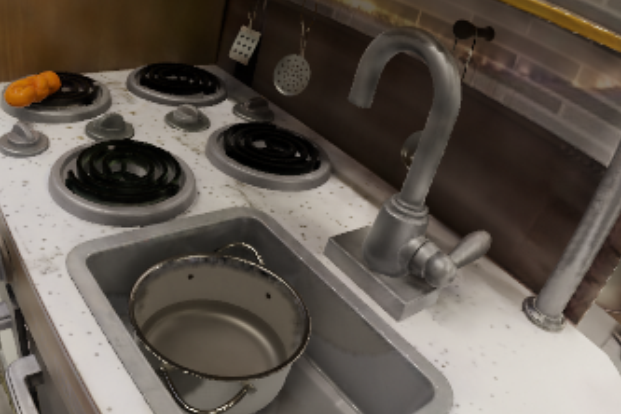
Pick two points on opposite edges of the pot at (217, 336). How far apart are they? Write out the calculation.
Physical span ≈ 13.3 cm
Opposite edges: (175, 255), (272, 400)
Span in the image = √((272 - 175)² + (400 - 255)²) = 174 px
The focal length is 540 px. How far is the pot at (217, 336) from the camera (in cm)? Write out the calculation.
Distance = focal length · physical span / span in the image = 540 · 13.3 / 174 = 41.3 cm
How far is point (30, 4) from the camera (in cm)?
56.8
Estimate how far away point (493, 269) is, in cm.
48.8
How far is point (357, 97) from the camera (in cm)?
41.5
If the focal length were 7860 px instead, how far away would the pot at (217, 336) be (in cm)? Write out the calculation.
Distance = focal length · physical span / span in the image = 7860 · 13.3 / 174 = 600.8 cm
